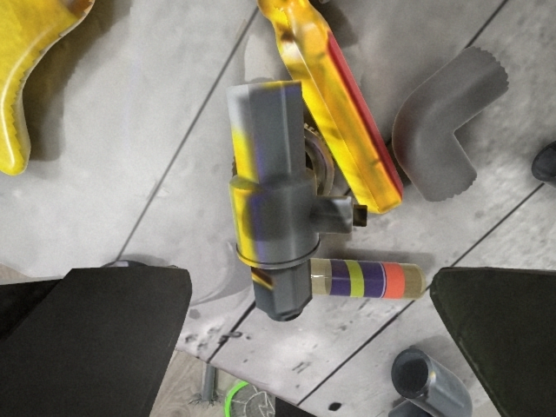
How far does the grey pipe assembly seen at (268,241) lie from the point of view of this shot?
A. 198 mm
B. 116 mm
B.
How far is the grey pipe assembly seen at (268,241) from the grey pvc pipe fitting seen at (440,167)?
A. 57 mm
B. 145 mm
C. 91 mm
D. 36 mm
C.
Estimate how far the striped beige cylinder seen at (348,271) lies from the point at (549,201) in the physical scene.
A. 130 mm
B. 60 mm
A.
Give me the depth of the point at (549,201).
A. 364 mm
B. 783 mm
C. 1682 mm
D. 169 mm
D.
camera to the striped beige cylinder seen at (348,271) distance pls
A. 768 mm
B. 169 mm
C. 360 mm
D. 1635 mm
B.
